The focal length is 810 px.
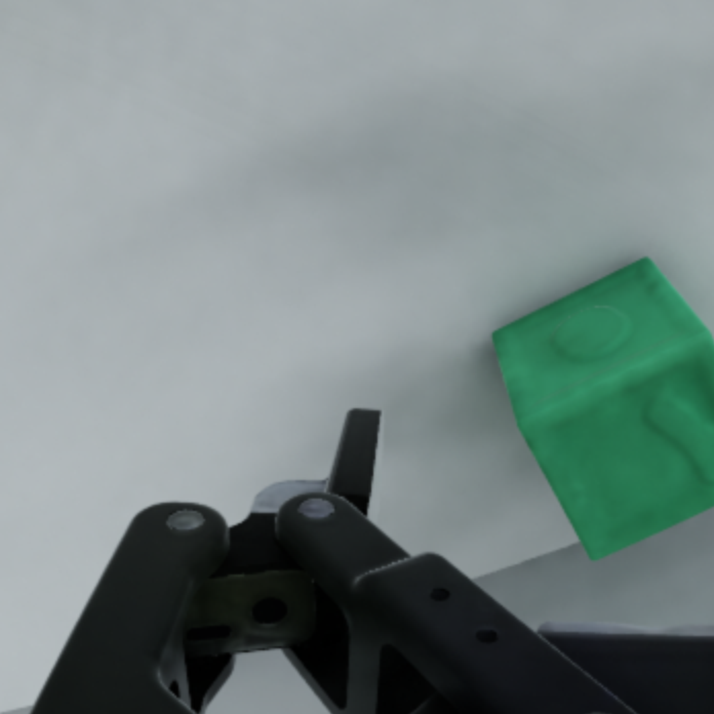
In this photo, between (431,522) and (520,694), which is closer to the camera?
(520,694)

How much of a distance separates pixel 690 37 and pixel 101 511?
248 mm

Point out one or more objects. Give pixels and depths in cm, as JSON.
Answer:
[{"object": "green cube", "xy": [632, 409], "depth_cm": 19.6}]

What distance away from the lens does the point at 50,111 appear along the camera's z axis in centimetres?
21.5

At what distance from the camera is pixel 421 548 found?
0.934ft

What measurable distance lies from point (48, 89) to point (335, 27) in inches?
3.25

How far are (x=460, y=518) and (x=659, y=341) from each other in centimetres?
11.1

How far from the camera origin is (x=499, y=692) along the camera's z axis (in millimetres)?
74

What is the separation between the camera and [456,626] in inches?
3.30

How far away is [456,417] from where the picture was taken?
0.26 meters

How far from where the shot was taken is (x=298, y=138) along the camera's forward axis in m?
0.22

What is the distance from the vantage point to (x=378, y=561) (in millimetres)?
102

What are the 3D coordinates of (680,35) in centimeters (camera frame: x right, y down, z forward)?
(8.9, -9.1, 20.2)

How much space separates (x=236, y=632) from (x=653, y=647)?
0.06 m

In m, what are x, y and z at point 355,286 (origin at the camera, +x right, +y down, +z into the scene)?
(0.000, -0.021, 0.239)

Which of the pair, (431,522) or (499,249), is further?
(431,522)

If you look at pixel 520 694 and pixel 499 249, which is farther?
pixel 499 249

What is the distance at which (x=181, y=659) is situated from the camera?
0.10 metres
